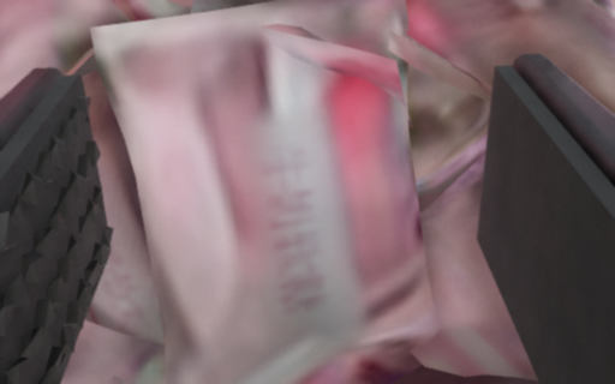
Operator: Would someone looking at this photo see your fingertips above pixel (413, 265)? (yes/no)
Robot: Yes.
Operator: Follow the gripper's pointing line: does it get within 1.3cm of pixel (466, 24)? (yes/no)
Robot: No.
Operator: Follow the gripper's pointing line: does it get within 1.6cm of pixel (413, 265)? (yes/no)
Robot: No.
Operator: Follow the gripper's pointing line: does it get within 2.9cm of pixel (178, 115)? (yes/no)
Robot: Yes.
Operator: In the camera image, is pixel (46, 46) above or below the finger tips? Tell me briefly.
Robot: In the camera image, pixel (46, 46) is above the finger tips.
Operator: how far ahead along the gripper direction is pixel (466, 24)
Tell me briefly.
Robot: Around 2.6cm to go.
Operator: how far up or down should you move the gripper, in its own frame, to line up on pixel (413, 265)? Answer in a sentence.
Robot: It's 2.2cm down.
